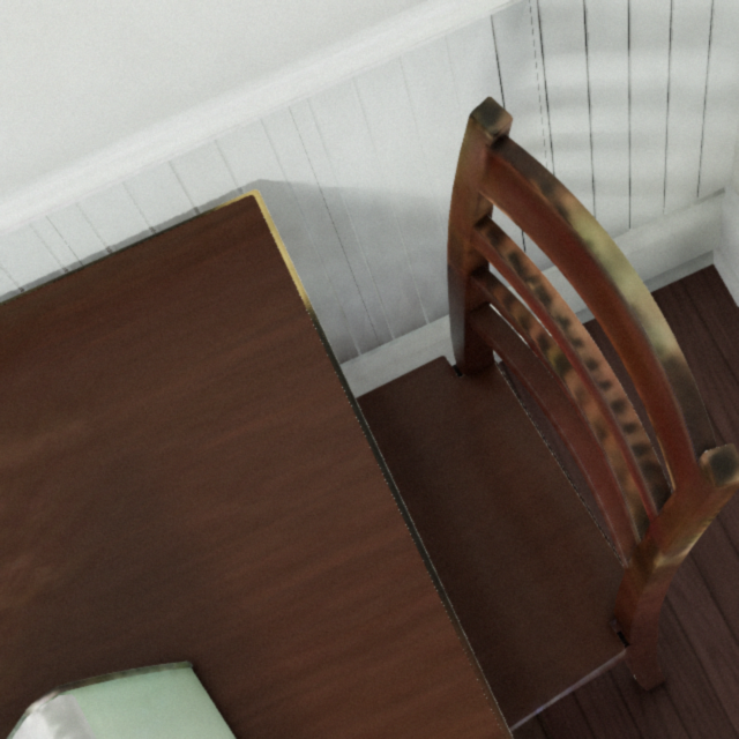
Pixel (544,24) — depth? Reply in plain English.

Roughly 6.0 feet from the viewpoint.

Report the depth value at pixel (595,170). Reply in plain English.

Roughly 7.2 feet.

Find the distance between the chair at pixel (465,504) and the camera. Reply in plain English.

About 6.7 feet.

